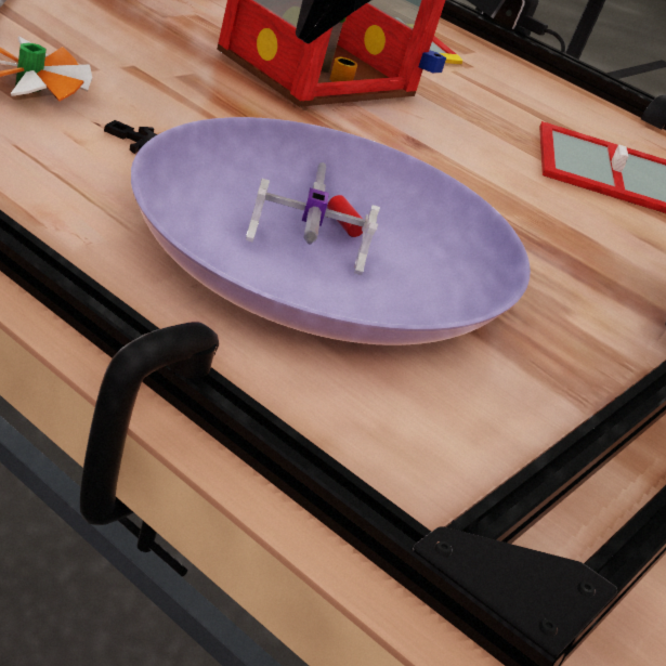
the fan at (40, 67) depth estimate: 809mm
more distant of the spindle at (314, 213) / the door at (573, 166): the door
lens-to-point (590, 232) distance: 874mm
